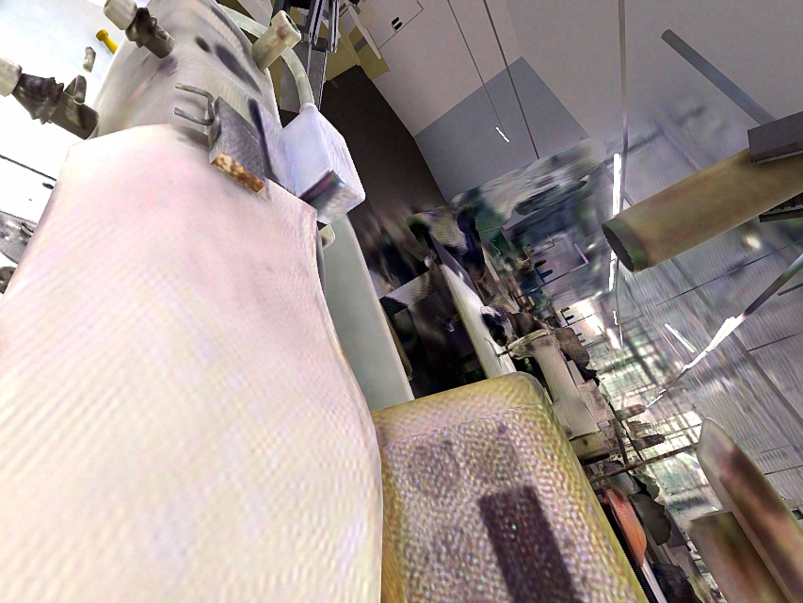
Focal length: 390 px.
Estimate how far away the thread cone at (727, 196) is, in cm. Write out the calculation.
Actual span ≈ 3.7 cm
Edges: (711, 164), (741, 224)
Span in pixels = √((741 - 711)² + (224 - 164)²) = 67 px
Depth = focal length · actual span / span in pixels = 390 · 3.7 / 67 = 21.5 cm
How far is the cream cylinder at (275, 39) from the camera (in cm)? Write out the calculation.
Actual span ≈ 3.2 cm
Edges: (254, 62), (293, 21)
Span in pixels = √((293 - 254)² + (62 - 21)²) = 57 px
Depth = focal length · actual span / span in pixels = 390 · 3.2 / 57 = 21.9 cm
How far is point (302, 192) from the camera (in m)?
0.19
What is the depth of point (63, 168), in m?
0.13
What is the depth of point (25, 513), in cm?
6.8
